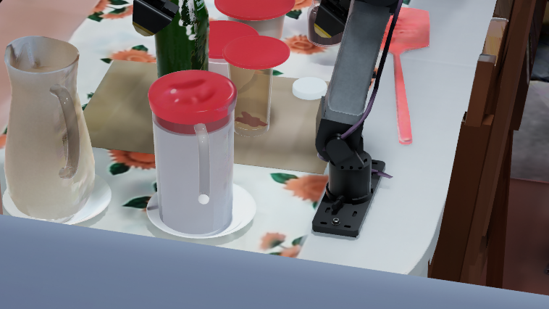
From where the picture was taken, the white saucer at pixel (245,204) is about 2.89 m away.
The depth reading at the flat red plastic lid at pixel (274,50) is 3.02 m.
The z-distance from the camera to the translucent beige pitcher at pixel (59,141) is 2.80 m.
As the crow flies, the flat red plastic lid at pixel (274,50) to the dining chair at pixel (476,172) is 0.39 m.
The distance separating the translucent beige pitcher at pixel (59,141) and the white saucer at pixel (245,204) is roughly 0.29 m.
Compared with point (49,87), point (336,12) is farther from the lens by 0.44 m.
